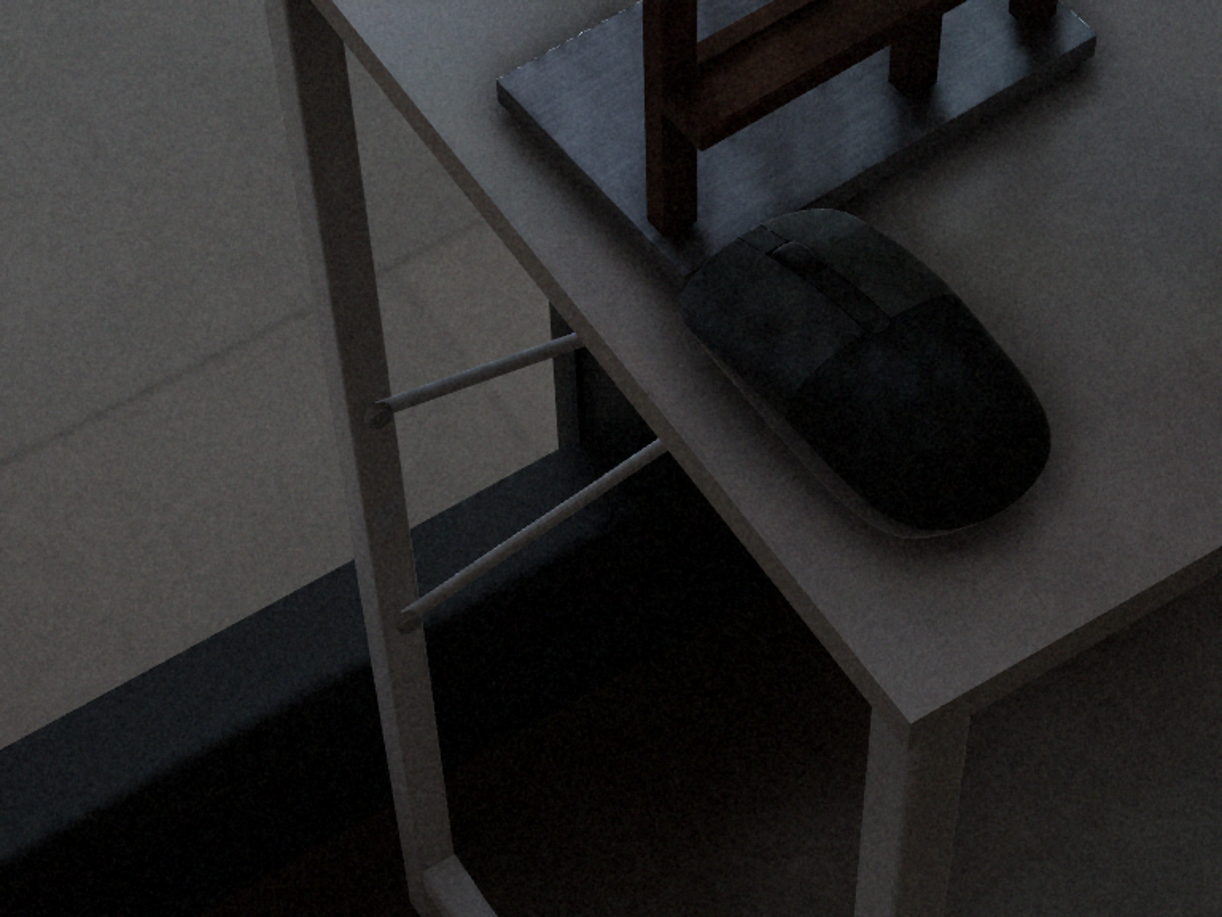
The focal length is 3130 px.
**Question:** Looking at the picture, what's the actual width of the black mouse?
Options: 6 centimetres | 9 centimetres
**Answer:** 6 centimetres

